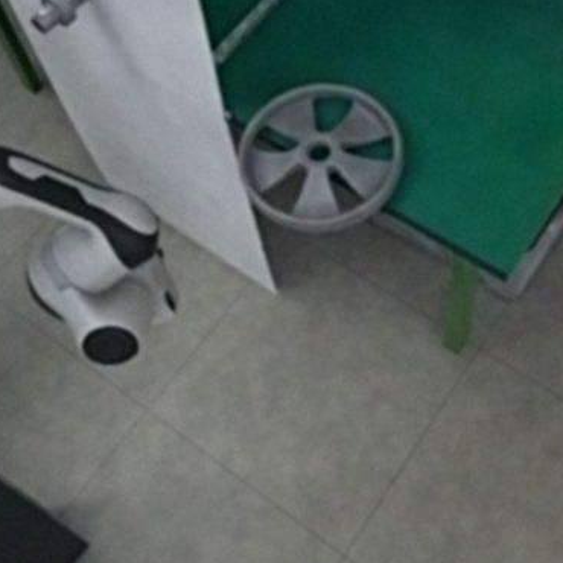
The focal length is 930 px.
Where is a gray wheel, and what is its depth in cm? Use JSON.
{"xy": [276, 114], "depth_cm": 171.3}
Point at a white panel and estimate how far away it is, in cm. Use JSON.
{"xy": [206, 200], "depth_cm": 219.8}
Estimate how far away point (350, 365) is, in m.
2.340
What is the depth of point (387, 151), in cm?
167.1
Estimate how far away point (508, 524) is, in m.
2.115
